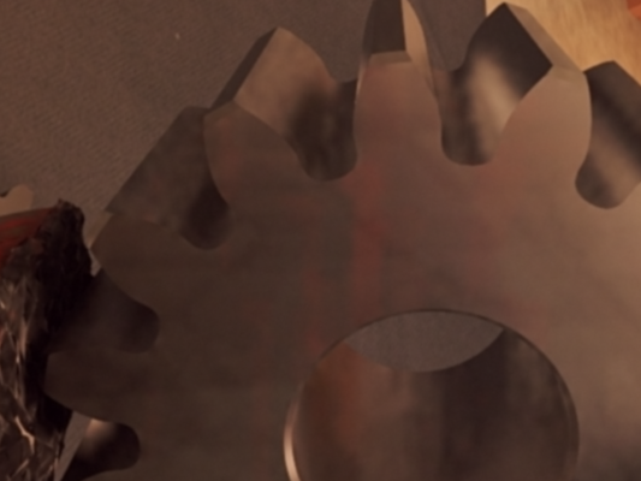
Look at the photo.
Input: Checking: how far is the gear at 573,443 from my camera right now? Answer in millimetres. Format: JSON
Output: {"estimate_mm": 61}
Input: camera to the surface at 34,475 distance pls
Answer in millimetres. Format: JSON
Output: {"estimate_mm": 63}
Input: Give the depth of the surface at 512,78 relative to the camera. Answer in millimetres. Format: JSON
Output: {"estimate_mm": 59}
